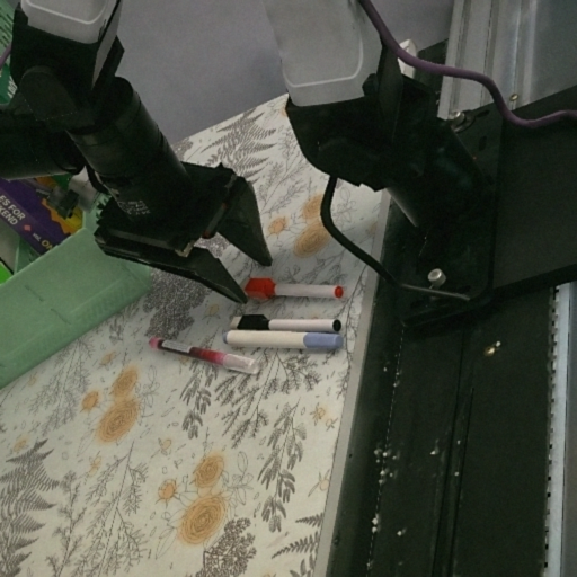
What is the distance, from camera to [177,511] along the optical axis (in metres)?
0.87

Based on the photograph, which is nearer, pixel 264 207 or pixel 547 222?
pixel 547 222

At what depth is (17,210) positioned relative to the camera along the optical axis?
1.07 meters

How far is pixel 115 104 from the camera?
2.770 ft

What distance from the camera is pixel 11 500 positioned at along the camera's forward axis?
3.328 ft

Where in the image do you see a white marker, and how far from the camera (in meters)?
(326, 292), 0.920 meters

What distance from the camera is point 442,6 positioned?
1121 mm

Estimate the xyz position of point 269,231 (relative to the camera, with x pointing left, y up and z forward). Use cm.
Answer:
(1.6, 4.9, 104.0)

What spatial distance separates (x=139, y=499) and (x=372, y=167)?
0.32 metres

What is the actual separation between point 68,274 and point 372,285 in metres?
0.30

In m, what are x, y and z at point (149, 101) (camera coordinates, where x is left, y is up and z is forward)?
(0.148, 0.199, 1.278)

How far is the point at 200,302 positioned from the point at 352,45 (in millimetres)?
350

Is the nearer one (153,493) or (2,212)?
(153,493)

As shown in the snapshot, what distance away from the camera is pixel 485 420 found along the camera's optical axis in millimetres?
744

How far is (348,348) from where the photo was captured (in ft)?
2.87

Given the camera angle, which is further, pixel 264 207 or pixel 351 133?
pixel 264 207

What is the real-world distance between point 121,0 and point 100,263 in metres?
0.32

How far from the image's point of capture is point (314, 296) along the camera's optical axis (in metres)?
0.94
